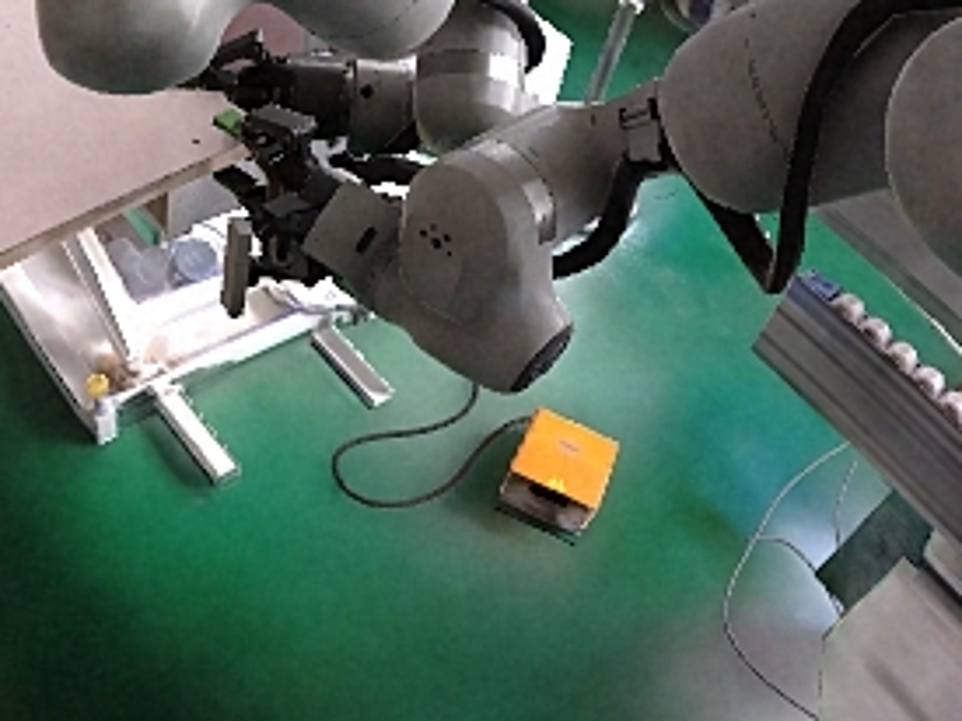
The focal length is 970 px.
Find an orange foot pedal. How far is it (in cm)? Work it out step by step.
Position in the image: (550, 481)
Endpoints: (535, 527), (581, 427)
Size in pixels = sqrt((581 - 535)^2 + (527 - 427)^2) = 110 px
True size: about 21.6 cm
Depth = focal length * true size / size in pixels = 970 * 21.6 / 110 = 190.5 cm
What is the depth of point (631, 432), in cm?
204.6
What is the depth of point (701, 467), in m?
2.020
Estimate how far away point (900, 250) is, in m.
1.029
